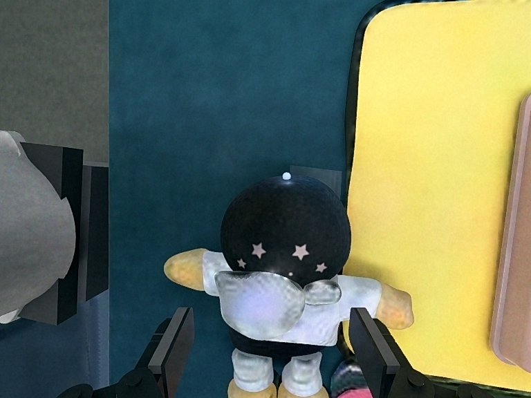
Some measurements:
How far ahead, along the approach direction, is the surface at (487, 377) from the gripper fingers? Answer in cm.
Approx. 3 centimetres
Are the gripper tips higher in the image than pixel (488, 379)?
Yes
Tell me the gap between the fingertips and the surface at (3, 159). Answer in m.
Approx. 0.25 metres
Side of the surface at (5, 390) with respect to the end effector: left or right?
Left
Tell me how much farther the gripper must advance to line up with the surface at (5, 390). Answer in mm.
Approx. 124 millimetres
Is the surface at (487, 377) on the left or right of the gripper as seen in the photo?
Right
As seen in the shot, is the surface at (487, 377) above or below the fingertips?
Below
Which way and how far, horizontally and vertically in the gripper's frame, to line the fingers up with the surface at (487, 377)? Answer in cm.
Right by 17 centimetres, down by 9 centimetres
